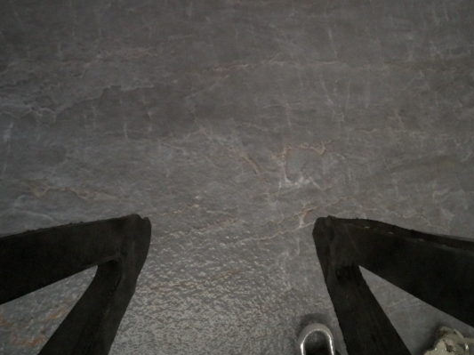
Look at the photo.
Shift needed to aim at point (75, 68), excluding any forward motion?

10.1 centimeters left and 6.9 centimeters up, roughly.

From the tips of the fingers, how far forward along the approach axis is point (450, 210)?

Close to 11.0 centimeters.

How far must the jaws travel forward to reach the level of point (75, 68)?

8.2 centimeters forward.

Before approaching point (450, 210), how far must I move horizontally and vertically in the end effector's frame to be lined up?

Move 18.2 centimeters right and 3.6 centimeters down.

